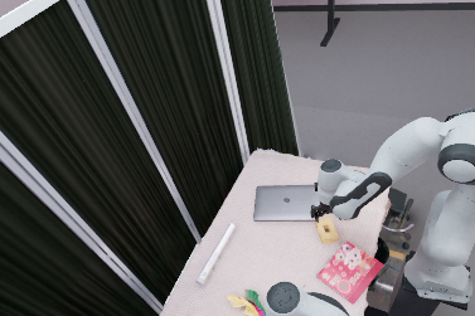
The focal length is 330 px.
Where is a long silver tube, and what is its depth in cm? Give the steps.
Position in the image: (209, 266)
Endpoints: (198, 284), (233, 222)
Size in pixels = √((233 − 198)² + (284 − 222)²) = 71 px
True size ≈ 32.4 cm
Distance from the camera = focal length × true size ÷ size in pixels = 330 × 32.4 ÷ 71 = 150.6 cm
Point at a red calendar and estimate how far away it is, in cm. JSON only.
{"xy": [358, 273], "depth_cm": 130.0}
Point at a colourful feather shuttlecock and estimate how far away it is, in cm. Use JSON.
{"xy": [252, 310], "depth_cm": 127.8}
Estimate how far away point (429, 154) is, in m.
0.83
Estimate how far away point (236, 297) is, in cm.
132.2
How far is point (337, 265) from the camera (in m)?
1.34
